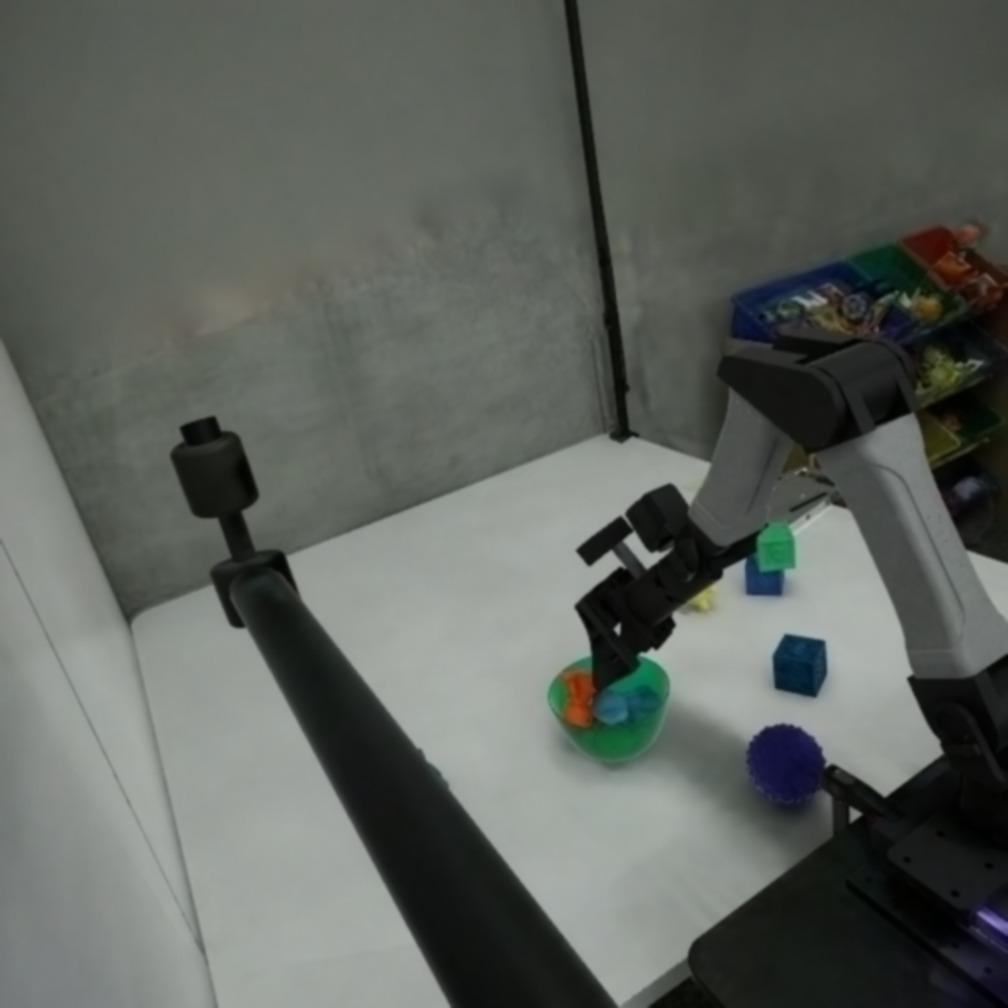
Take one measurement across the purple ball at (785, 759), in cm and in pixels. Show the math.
Real size: about 8.3 cm
Edge pixels: (776, 800), (793, 724)
Size in the image = sqrt((793 - 776)^2 + (800 - 724)^2) = 78 px
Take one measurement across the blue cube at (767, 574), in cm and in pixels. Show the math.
Real size: about 5.7 cm
Edge pixels: (745, 574), (783, 574)
Size in the image = 783 - 745 = 38 px
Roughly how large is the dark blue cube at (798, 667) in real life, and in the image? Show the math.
Real size: about 7.5 cm
Edge pixels: (794, 692), (804, 636)
Size in the image = sqrt((804 - 794)^2 + (692 - 636)^2) = 57 px
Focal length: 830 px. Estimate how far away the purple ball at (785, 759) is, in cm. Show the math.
Distance = focal length * real size / size in the image = 830 * 8.3 / 78 = 88.3 cm
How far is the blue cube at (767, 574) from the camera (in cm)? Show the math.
Distance = focal length * real size / size in the image = 830 * 5.7 / 38 = 124.5 cm
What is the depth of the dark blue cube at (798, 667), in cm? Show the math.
Distance = focal length * real size / size in the image = 830 * 7.5 / 57 = 109.2 cm
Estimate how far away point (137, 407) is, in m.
1.557
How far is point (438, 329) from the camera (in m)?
1.799
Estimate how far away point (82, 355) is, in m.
1.489
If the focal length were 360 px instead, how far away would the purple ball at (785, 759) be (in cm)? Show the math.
Distance = focal length * real size / size in the image = 360 * 8.3 / 78 = 38.3 cm
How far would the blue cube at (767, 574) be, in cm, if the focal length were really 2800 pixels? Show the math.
Distance = focal length * real size / size in the image = 2800 * 5.7 / 38 = 420.0 cm
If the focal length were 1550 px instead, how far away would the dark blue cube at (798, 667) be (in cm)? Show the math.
Distance = focal length * real size / size in the image = 1550 * 7.5 / 57 = 203.9 cm
